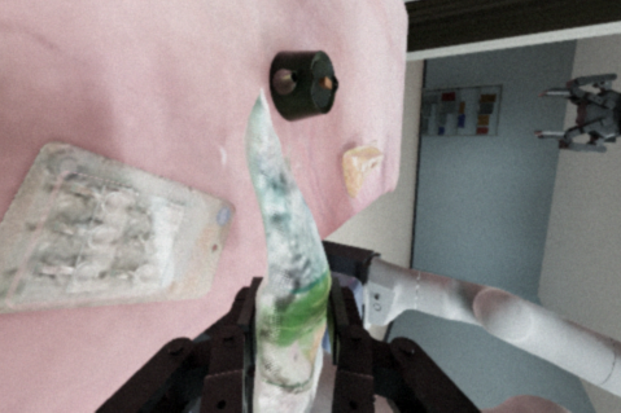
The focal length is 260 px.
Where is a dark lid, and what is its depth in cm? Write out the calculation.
Pixel: (322, 77)
Opposite edges: (321, 59), (321, 107)
Size in pixels = 107 - 59 = 48 px
Physical size ≈ 6.0 cm
Depth = focal length * physical size / size in pixels = 260 * 6.0 / 48 = 32.5 cm
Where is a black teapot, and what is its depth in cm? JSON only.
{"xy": [287, 99], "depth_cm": 33.9}
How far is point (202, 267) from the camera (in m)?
0.27
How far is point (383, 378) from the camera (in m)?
0.10
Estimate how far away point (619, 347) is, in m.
0.56
